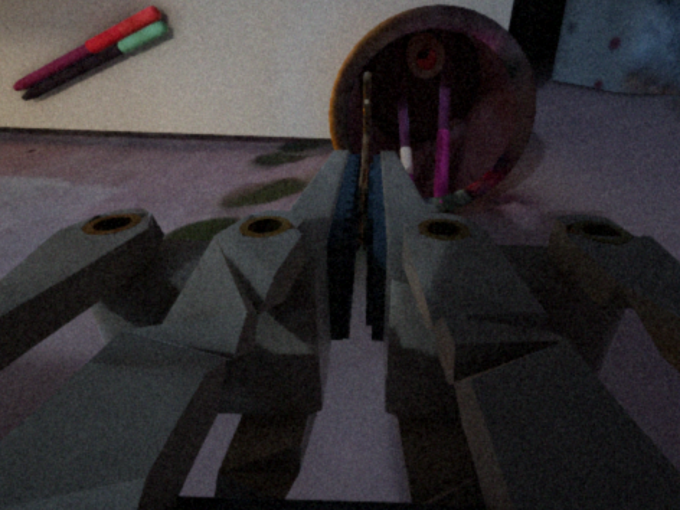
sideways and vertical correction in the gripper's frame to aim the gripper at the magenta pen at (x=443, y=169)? Move the gripper 46 mm right and 28 mm down.
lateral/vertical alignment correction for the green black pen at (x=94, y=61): Just 234 mm left and 32 mm up.
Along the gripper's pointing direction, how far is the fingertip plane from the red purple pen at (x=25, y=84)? Estimated 237 mm.
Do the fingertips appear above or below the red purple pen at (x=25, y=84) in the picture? In the picture, the fingertips are below the red purple pen at (x=25, y=84).
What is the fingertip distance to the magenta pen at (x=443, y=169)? About 129 mm.
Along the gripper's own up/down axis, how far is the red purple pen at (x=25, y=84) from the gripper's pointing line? About 13 mm up.
